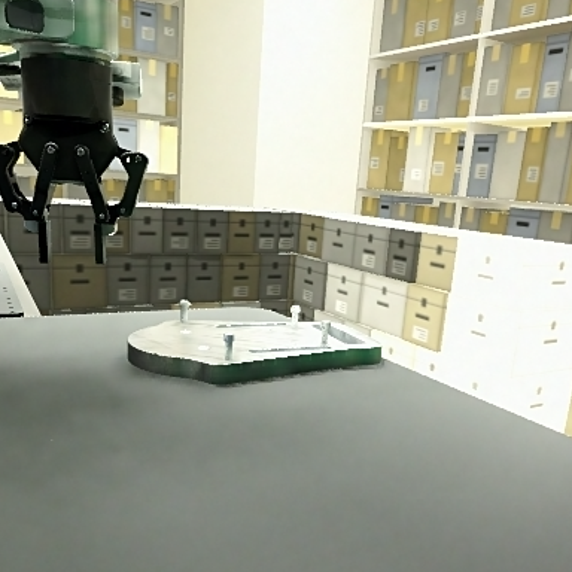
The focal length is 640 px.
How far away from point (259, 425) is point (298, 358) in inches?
6.04

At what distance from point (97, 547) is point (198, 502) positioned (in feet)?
0.235

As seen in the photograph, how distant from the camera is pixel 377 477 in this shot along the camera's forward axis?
1.415 feet

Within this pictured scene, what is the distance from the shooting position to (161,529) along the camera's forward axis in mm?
347

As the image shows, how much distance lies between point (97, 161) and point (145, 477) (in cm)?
30.0

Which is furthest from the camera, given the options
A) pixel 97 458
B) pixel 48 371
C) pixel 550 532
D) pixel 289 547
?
pixel 48 371

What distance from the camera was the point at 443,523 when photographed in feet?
1.230

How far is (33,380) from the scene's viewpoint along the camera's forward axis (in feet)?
1.909

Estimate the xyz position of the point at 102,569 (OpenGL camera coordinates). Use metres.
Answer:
(-0.092, -0.143, -0.307)

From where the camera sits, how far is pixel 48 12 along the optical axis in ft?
1.688

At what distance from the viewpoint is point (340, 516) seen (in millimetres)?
375

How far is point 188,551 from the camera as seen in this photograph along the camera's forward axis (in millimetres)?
327

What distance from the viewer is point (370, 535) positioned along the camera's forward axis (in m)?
0.356

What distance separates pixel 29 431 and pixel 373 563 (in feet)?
0.920

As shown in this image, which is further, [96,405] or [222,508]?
[96,405]

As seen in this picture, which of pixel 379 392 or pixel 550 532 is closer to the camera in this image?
pixel 550 532

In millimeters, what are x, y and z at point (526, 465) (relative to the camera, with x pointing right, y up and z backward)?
(181, -136, -468)
